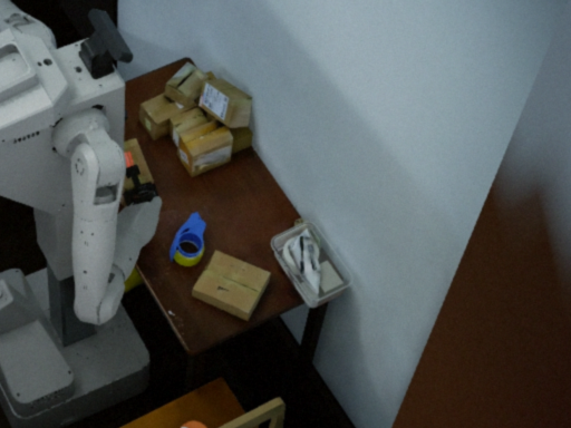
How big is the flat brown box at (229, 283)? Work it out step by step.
Real span ≈ 19.2 cm
Edges: (203, 271), (260, 297)
Span in pixels = √((260 - 203)² + (297 - 271)²) = 63 px
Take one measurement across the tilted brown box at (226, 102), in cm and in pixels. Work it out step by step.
Real span ≈ 11.9 cm
Edges: (216, 119), (236, 87)
Span in pixels = √((236 - 216)² + (119 - 87)²) = 38 px
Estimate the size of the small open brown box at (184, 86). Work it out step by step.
Real span ≈ 13.2 cm
Edges: (172, 99), (201, 70)
Span in pixels = √((201 - 172)² + (99 - 70)²) = 41 px
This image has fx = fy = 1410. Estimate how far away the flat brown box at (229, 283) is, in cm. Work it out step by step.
Distance from the camera = focal length × real span / span in pixels = 1410 × 19.2 / 63 = 429.7 cm
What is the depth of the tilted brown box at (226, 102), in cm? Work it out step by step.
Distance from the camera = focal length × real span / span in pixels = 1410 × 11.9 / 38 = 441.6 cm
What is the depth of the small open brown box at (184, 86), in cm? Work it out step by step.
Distance from the camera = focal length × real span / span in pixels = 1410 × 13.2 / 41 = 454.0 cm
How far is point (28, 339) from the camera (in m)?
4.54
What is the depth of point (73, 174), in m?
3.67
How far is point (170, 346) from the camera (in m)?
5.07
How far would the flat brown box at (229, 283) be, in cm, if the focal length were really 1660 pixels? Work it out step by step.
Distance from the camera = focal length × real span / span in pixels = 1660 × 19.2 / 63 = 505.9 cm
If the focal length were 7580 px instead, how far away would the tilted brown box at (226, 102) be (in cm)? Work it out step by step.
Distance from the camera = focal length × real span / span in pixels = 7580 × 11.9 / 38 = 2373.7 cm
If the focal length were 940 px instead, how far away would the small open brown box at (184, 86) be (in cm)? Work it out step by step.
Distance from the camera = focal length × real span / span in pixels = 940 × 13.2 / 41 = 302.6 cm
